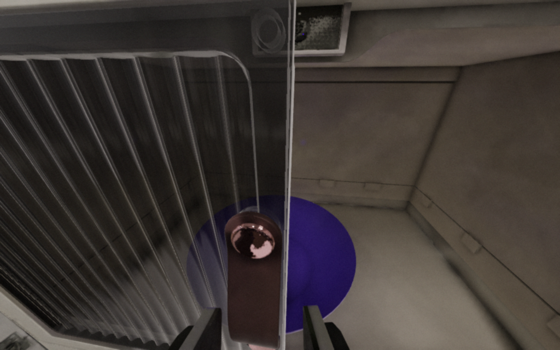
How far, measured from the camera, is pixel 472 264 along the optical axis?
22.1 centimetres

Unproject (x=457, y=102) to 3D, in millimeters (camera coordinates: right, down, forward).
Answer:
(261, -107, 258)

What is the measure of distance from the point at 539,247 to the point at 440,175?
13.8cm

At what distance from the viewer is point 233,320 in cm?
6.4

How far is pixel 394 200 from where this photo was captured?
1.194ft

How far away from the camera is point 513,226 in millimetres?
181

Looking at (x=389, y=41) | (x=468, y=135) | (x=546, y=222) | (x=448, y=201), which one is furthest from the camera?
(x=448, y=201)

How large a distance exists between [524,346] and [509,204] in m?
0.134

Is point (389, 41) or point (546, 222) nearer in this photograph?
point (389, 41)

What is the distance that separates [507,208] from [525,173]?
39 millimetres

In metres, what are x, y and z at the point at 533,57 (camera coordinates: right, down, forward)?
(0.252, -0.116, 0.174)

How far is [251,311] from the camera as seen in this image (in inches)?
2.49

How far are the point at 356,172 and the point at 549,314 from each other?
247 millimetres

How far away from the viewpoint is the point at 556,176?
15.3 cm

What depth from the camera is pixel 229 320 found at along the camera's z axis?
0.064 metres

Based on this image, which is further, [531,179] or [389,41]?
[531,179]

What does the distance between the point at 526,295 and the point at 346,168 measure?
24.4 cm

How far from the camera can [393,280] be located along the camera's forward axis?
0.755 ft

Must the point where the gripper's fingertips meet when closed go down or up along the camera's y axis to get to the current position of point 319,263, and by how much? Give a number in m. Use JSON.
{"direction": "down", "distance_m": 0.052}

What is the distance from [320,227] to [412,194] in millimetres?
220

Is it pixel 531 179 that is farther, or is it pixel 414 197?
pixel 414 197

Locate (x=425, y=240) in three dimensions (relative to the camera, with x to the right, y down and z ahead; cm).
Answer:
(24.3, 10.9, 29.3)

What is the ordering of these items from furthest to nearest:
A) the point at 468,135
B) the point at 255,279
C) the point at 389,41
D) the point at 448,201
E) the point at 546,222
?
the point at 448,201 → the point at 468,135 → the point at 546,222 → the point at 389,41 → the point at 255,279

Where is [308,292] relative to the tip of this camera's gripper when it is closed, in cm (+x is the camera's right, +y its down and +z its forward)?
(4.0, 7.0, 12.5)

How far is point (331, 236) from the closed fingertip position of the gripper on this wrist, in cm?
18.9

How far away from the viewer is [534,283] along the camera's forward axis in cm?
16.3

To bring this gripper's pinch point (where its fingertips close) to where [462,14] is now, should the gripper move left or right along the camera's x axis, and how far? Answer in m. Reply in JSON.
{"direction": "right", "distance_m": 0.049}
